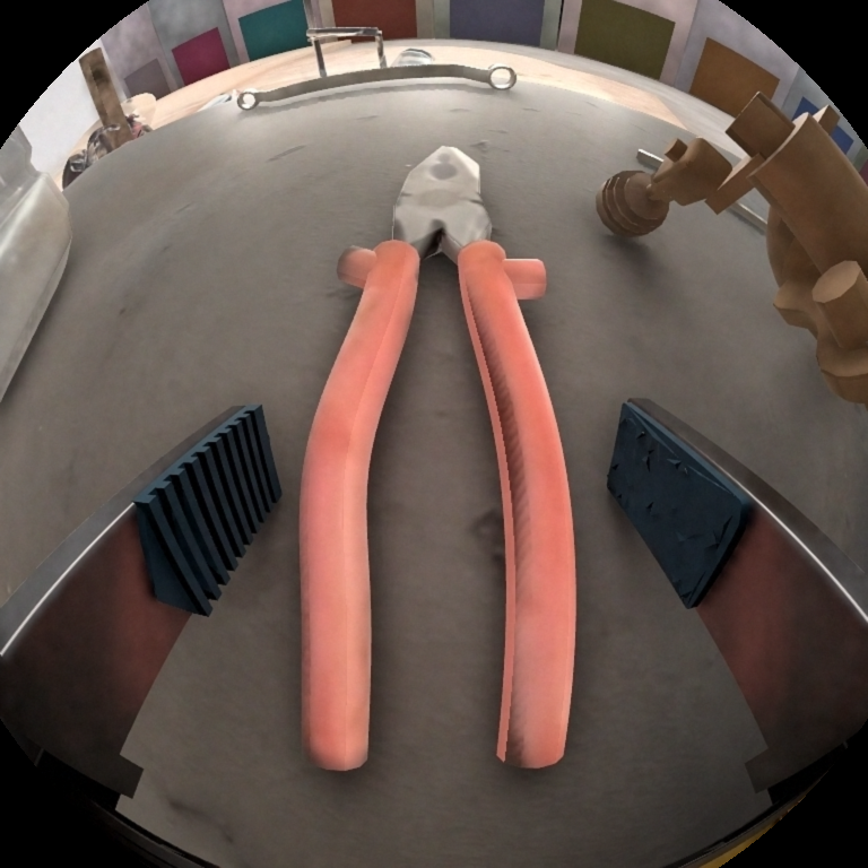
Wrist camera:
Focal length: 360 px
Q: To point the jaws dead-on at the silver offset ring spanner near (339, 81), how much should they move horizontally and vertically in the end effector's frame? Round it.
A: The lateral and vertical move bringing the gripper in line with the silver offset ring spanner near (339, 81) is 9 cm left and 24 cm up.
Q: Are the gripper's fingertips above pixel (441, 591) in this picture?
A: Yes.
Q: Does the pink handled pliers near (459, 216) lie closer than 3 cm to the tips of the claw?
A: no
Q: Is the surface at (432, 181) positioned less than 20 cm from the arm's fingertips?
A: yes
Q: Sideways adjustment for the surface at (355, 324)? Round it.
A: The left/right gap between the gripper fingers and the surface at (355, 324) measures 2 cm left.
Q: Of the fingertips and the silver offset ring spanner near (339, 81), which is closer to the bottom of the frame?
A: The fingertips are nearer the bottom of the frame than the silver offset ring spanner near (339, 81).
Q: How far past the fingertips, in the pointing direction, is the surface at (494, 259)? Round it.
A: Looking down the gripper's axis, the fingertips are behind the surface at (494, 259) by 3 cm.
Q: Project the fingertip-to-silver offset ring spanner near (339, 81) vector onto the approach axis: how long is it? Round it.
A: In the pointing direction, the distance still to close between the jaws and the silver offset ring spanner near (339, 81) is 24 cm.
